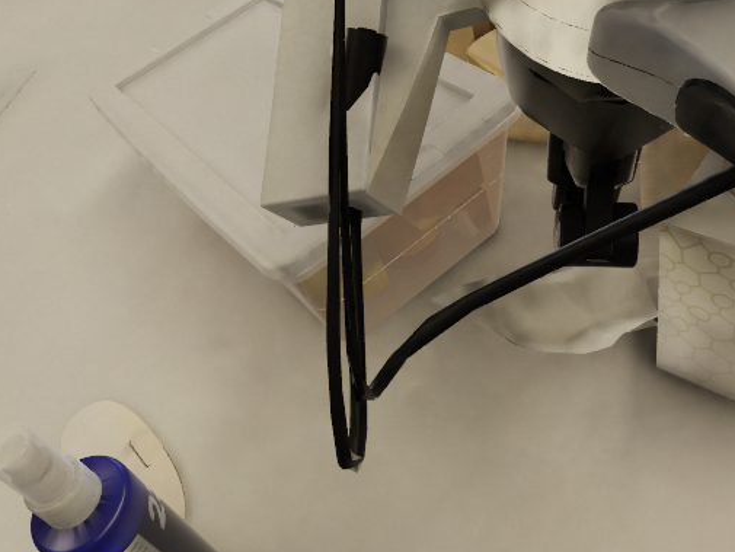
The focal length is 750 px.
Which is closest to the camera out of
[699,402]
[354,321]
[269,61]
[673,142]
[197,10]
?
[354,321]

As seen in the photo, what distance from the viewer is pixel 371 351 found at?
0.529 m

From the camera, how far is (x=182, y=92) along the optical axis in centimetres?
60.6

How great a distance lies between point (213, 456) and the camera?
508 mm

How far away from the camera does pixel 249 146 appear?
52.9 centimetres

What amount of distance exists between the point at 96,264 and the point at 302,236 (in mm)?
317

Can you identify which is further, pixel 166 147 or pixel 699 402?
pixel 166 147

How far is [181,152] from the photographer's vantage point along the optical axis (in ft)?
1.764

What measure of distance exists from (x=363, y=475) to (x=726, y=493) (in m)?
0.206

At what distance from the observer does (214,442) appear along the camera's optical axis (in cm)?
51.6

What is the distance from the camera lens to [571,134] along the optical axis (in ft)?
0.798

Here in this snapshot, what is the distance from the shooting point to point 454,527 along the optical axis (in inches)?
16.94

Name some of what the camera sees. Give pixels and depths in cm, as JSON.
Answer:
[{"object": "plastic bin", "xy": [428, 223], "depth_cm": 50.0}]

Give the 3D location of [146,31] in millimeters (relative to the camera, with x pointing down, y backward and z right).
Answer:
(-321, -974, -290)

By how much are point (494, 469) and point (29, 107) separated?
2.496 feet

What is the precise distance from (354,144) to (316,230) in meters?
0.244

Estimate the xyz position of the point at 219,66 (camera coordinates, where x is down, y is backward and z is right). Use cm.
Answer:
(-17.4, -61.7, -12.3)

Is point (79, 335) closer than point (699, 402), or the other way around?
point (699, 402)
